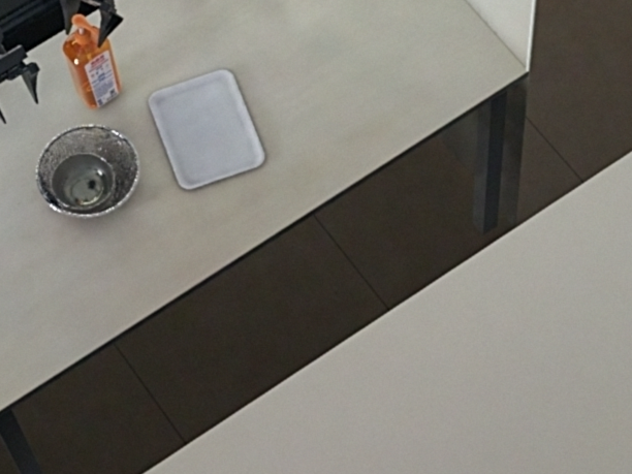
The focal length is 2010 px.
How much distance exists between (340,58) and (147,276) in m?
0.656

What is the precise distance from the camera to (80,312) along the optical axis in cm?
415.0

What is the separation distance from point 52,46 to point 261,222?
649mm

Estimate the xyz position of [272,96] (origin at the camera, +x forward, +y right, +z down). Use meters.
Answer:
(4.358, -0.095, -0.304)

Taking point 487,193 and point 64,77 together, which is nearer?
point 64,77

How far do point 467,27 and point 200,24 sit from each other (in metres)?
0.586

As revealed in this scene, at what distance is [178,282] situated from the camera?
4170mm

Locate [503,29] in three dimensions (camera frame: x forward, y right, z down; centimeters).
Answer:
(435.7, 40.4, -44.7)

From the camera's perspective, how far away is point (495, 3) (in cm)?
431.5

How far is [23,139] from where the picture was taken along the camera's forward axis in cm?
433.9

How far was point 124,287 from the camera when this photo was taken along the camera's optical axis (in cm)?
417.0

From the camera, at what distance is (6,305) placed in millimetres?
4165

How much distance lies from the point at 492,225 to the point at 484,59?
0.735m

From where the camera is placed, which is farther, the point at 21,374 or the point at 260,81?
the point at 260,81

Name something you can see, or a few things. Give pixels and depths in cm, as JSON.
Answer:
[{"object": "large silver container", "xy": [131, 155], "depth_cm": 424.4}, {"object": "white tray", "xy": [211, 134], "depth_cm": 431.9}, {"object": "orange soap bottle", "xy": [101, 80], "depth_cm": 428.1}, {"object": "grey bowl", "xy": [75, 191], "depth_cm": 423.6}]

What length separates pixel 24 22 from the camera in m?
4.486

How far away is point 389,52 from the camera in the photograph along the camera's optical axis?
4.393m

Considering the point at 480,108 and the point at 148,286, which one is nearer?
the point at 148,286
